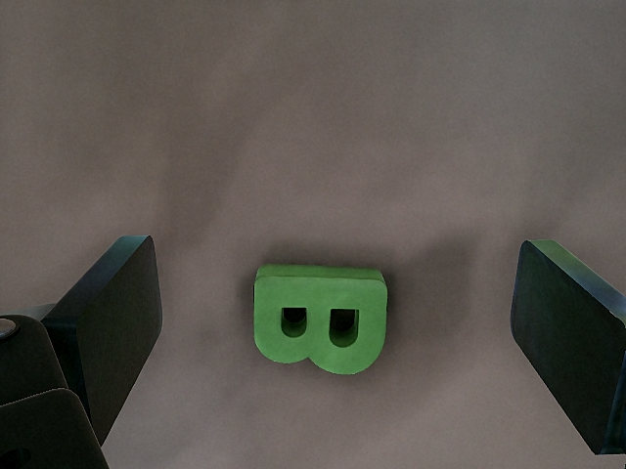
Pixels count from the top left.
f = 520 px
the spot at [372, 434] side-to-side offset from the fingertips - right 0.012 metres
finger alignment to the spot at [317, 152] - left 0.003 metres, then up 0.024 metres
the spot at [317, 152] camera distance - 0.118 metres
viewer distance to the spot at [372, 434] - 0.140 metres
the spot at [394, 245] sideways correction - right 0.016 metres
